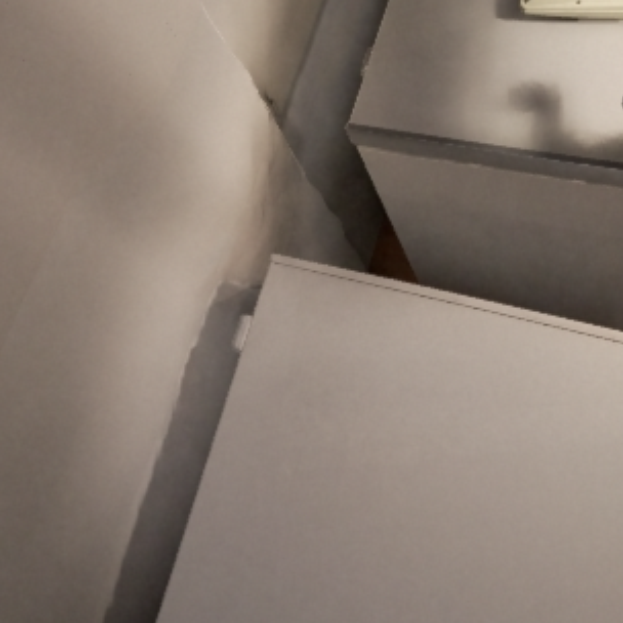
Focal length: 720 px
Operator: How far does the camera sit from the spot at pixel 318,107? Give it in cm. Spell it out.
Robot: One hundred twenty-nine centimetres.
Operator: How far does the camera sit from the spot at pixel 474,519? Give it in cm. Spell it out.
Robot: Eighty-six centimetres.
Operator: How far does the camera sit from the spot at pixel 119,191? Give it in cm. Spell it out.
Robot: Seventy-eight centimetres.
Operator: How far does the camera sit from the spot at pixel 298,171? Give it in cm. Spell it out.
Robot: One hundred thirteen centimetres.
